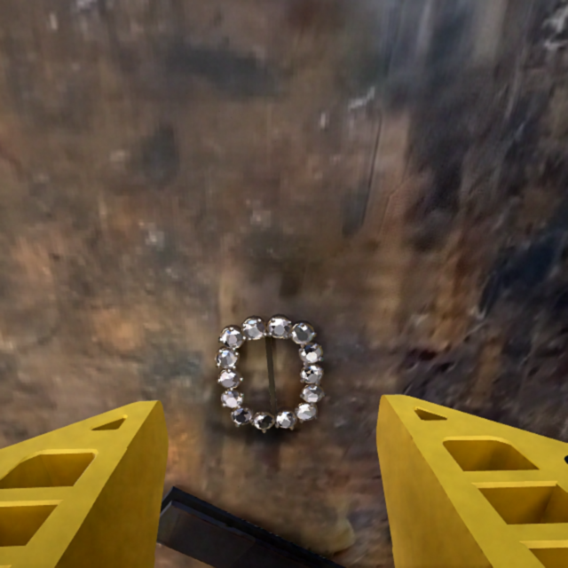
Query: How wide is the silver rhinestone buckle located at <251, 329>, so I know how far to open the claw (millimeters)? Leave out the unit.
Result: 25
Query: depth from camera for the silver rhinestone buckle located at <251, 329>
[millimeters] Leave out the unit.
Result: 95
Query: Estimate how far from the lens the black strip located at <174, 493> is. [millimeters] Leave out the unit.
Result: 115
